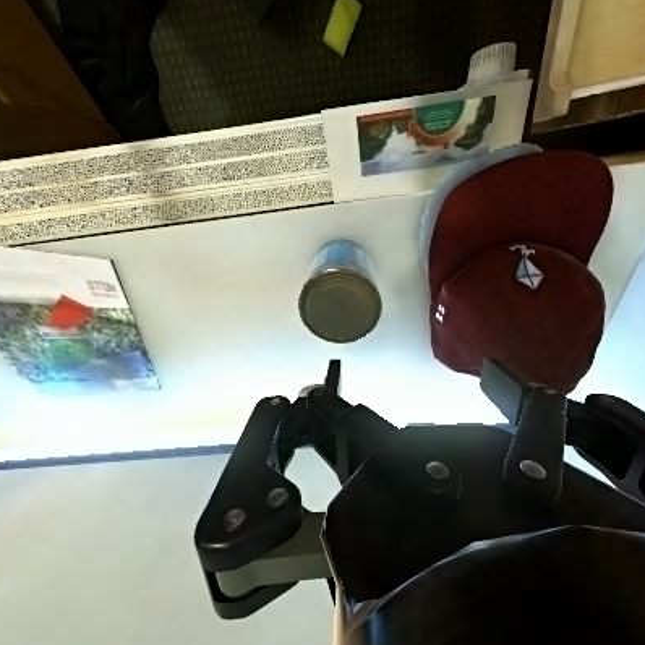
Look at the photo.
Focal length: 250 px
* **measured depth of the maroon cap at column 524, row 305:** 8in.
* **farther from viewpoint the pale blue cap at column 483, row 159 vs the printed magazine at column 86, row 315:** The printed magazine.
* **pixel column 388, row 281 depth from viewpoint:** 13in.
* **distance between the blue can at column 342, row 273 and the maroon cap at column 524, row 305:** 7in.
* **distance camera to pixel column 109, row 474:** 19in.
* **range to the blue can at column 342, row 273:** 8in.
